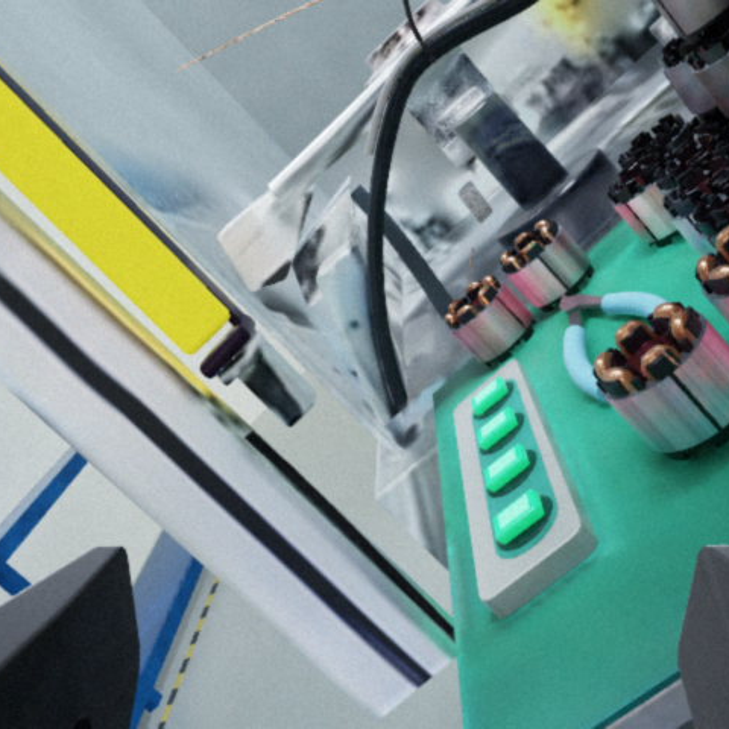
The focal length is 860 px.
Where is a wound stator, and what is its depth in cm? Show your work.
Position in the image: (533, 272)
Edges: (519, 289), (573, 241)
Span in pixels = √((573 - 519)² + (289 - 241)²) = 72 px
True span ≈ 3.6 cm
Depth = focal length × true span / span in pixels = 860 × 3.6 / 72 = 43.0 cm
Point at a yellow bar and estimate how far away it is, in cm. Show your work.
Position in the image: (96, 205)
Edges: (60, 230), (112, 179)
Span in pixels = √((112 - 60)² + (230 - 179)²) = 73 px
True span ≈ 3.3 cm
Depth = focal length × true span / span in pixels = 860 × 3.3 / 73 = 38.9 cm
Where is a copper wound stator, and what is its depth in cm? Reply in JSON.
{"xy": [655, 369], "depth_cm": 24.2}
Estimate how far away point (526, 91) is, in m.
0.838
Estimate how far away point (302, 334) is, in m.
0.487
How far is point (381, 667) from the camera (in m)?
0.460
